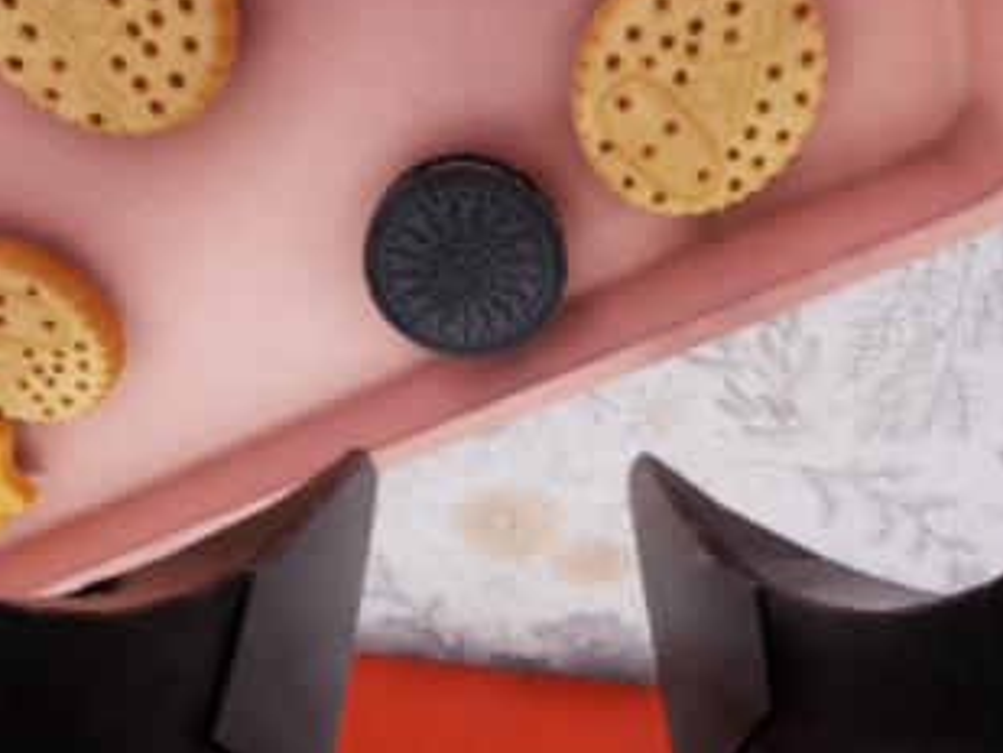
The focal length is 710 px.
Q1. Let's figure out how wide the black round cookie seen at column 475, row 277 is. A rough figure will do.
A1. Maybe 4 cm.

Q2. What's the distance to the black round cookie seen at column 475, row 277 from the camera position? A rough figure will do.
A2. It's 16 cm away.

